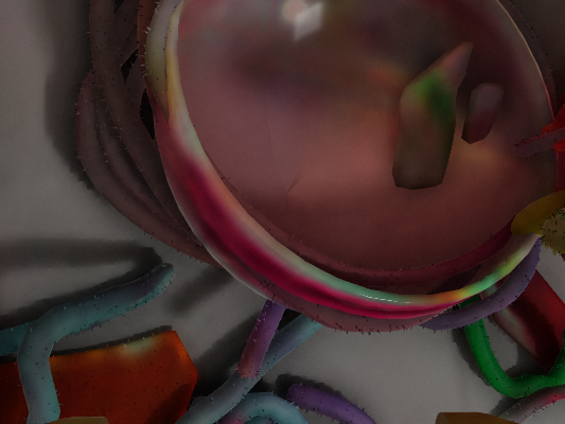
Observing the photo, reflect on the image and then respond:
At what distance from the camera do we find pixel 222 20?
0.652 ft

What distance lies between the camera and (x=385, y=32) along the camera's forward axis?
0.711 ft

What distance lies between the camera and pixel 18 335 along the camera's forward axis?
192mm

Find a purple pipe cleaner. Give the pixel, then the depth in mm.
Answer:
(317, 403), 212 mm

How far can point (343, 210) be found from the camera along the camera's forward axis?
215 millimetres

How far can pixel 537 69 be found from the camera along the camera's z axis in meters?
0.207

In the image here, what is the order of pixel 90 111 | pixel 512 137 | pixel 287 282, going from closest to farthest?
pixel 287 282 → pixel 90 111 → pixel 512 137

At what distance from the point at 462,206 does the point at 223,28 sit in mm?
79

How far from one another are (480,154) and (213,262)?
79mm

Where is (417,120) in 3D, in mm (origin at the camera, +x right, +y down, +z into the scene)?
(36, -25, 212)

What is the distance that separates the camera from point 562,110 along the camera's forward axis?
0.199 m

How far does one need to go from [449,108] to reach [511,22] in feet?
0.089

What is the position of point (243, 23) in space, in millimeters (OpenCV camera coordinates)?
(-10, -49, 203)

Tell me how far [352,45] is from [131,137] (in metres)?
0.071

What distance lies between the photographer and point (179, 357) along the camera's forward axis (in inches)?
8.12

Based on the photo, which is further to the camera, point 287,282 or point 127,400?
point 127,400

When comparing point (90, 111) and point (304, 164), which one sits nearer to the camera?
point (90, 111)

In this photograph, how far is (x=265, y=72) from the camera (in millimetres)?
211
